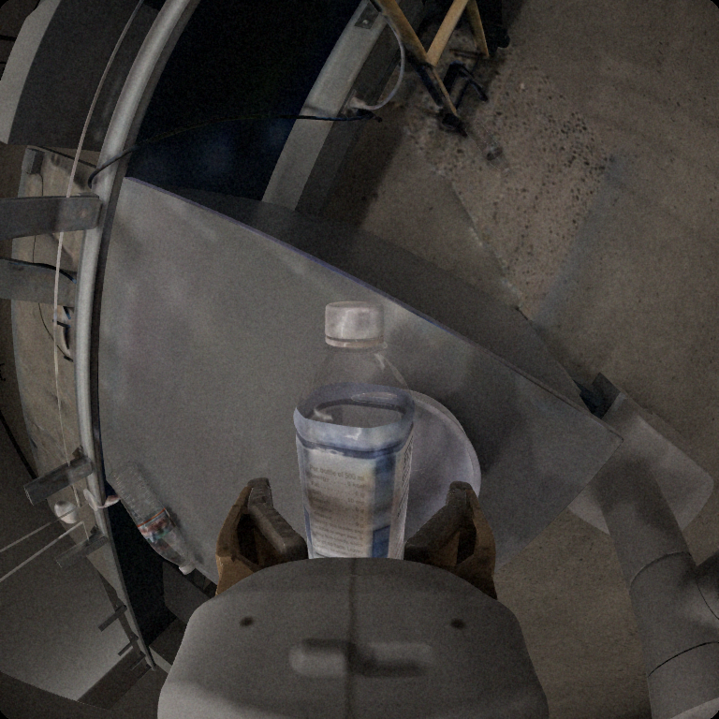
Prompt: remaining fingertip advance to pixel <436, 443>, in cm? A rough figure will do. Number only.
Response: 8

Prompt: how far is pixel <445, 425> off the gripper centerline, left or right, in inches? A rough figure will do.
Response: 3 right

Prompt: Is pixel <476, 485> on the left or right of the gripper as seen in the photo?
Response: right

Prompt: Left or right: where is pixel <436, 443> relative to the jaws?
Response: right

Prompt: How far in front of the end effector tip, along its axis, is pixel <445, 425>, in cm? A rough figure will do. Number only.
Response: 7

